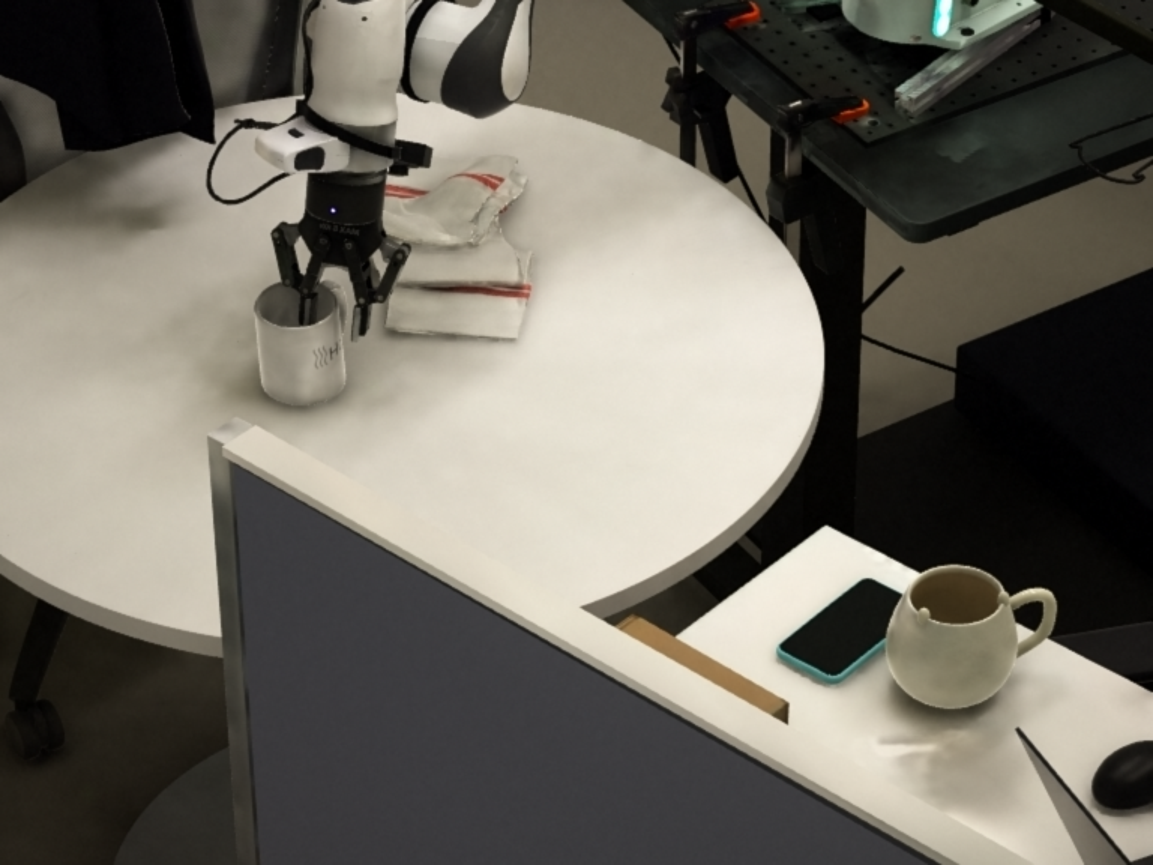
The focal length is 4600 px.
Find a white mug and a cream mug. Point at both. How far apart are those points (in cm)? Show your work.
White mug: at (289, 344), depth ≈ 439.8 cm
Cream mug: at (942, 646), depth ≈ 403.1 cm
Offset across the image ≈ 65.5 cm
Depth offset = 439.8 - 403.1 = 36.7 cm
Total distance = √(offset across the image² + depth offset²) = √(65.5² + 36.7²) = 75.1 cm
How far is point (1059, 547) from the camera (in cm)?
526.5
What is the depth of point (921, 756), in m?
4.042
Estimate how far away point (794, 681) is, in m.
4.123
